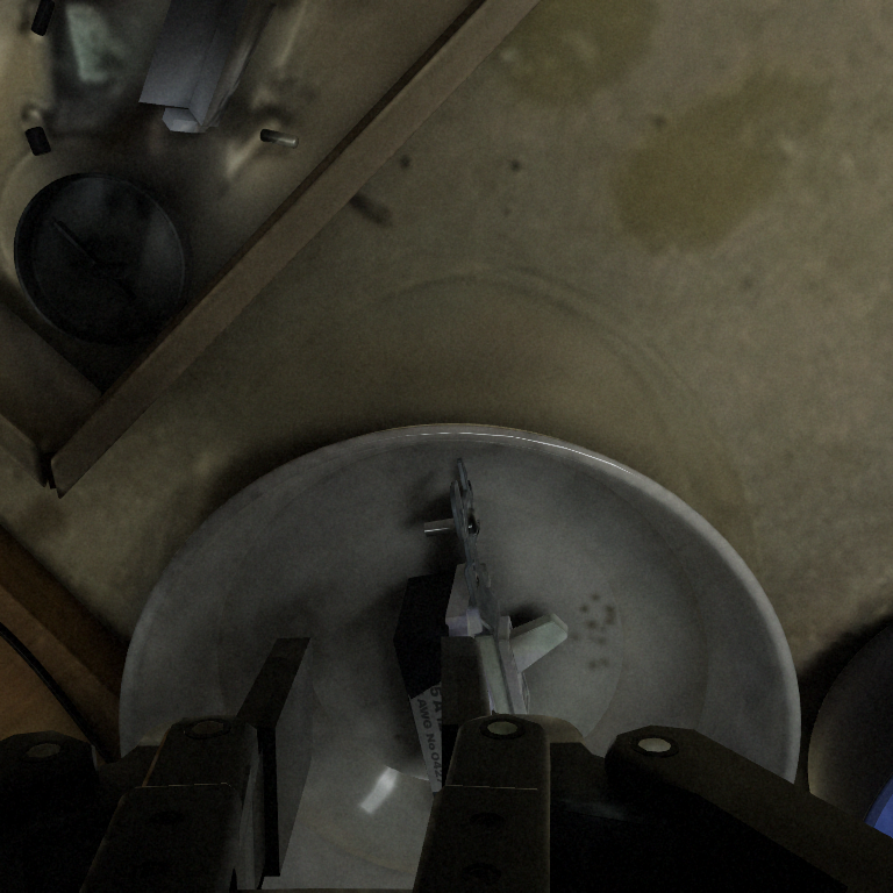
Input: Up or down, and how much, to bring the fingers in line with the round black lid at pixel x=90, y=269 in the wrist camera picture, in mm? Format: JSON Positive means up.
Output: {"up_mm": 73}
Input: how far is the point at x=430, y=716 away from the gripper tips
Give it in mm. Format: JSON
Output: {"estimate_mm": 59}
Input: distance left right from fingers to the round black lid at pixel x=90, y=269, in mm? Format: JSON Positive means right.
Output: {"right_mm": -70}
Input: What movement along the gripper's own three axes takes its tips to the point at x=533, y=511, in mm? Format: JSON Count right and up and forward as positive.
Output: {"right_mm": 32, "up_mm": 16, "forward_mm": 74}
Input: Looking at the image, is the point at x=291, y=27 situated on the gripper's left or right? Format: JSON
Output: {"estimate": "left"}
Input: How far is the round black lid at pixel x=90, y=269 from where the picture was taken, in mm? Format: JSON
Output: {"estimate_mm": 232}
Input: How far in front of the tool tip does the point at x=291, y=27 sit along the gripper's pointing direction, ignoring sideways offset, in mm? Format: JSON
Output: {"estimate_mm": 62}
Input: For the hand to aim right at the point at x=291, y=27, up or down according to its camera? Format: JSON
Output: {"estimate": "up"}
